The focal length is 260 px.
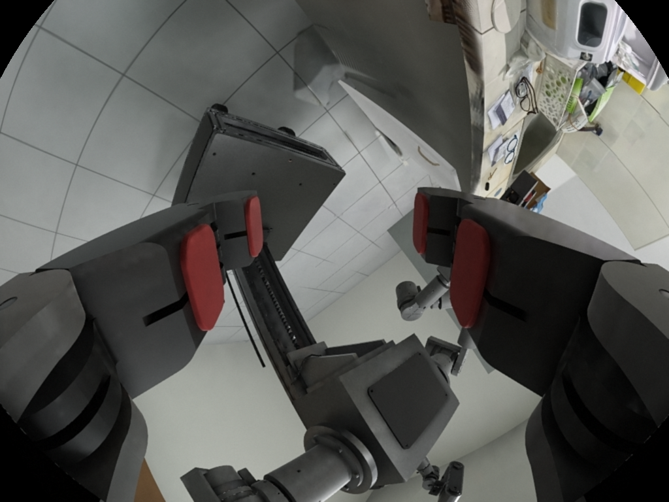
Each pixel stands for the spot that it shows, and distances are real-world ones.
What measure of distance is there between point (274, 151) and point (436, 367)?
29.25 inches

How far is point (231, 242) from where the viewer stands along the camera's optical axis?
0.131 metres

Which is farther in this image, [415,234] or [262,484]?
[262,484]

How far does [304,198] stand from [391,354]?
622mm

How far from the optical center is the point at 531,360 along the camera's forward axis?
5.1 cm

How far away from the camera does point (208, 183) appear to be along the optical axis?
654mm

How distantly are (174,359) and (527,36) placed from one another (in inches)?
20.46

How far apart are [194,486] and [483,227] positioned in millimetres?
421

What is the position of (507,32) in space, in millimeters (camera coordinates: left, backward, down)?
(-241, -211, -305)

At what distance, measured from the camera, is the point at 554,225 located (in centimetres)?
6.1

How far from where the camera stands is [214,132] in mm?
558

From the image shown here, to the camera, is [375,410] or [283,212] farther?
[283,212]

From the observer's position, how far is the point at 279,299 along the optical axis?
2.778 feet

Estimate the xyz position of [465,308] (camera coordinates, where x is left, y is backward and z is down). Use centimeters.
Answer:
(-4.3, -7.5, 1.9)

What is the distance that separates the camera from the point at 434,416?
1.510 feet

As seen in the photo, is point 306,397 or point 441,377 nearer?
point 306,397

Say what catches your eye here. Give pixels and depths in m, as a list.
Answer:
- card (501, 111): 0.362 m

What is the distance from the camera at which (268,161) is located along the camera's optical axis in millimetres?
713
